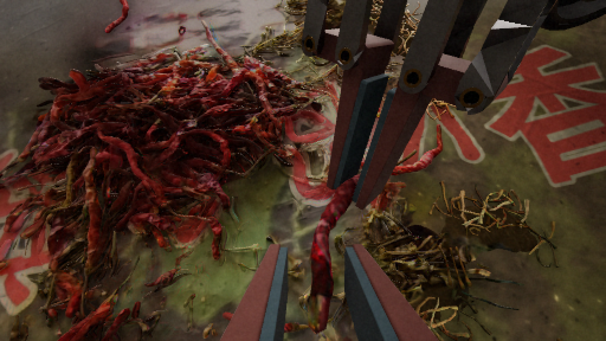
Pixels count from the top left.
**Determine the left-right offset of pixel [353, 236] from the fingertips.**
1.9 inches right, approximately.

**Is pixel [28, 335] leftwards compared to the claw?**
Yep.

**I'm aiming for pixel [522, 185]: left or right from here?**
Confirmed: right.

**how far up or down should you move the gripper, in its own frame, to line up on pixel [28, 335]?**
Estimate: 4.9 inches down.

**Report pixel [522, 185]'s offset above or below the gripper's aim line in the tool frame.**
0.3 inches up relative to the gripper axis.

